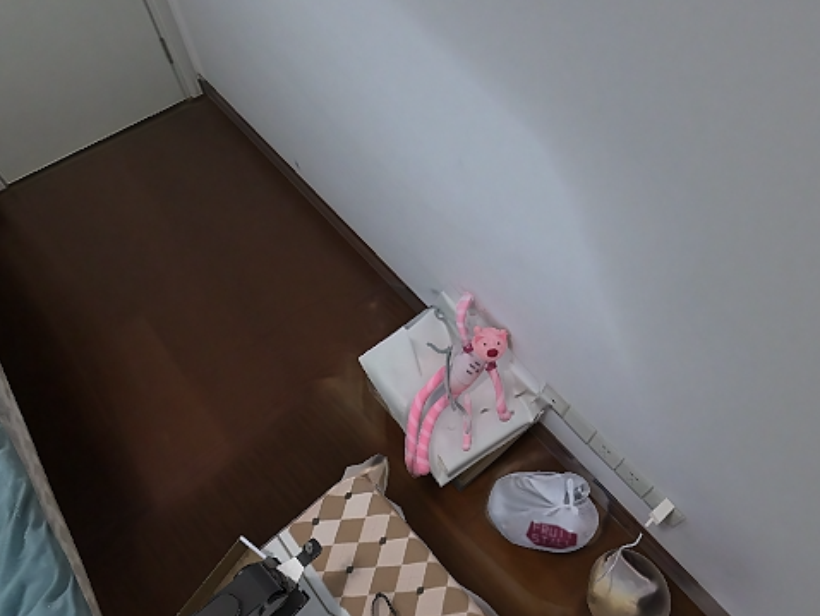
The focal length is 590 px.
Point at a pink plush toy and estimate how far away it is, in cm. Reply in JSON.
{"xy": [482, 342], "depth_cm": 152.4}
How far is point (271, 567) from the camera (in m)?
1.000
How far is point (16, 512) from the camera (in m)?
1.165
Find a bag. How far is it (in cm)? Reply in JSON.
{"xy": [627, 599], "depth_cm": 141.9}
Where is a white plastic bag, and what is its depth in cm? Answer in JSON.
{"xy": [563, 510], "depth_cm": 149.7}
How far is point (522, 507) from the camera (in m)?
1.525
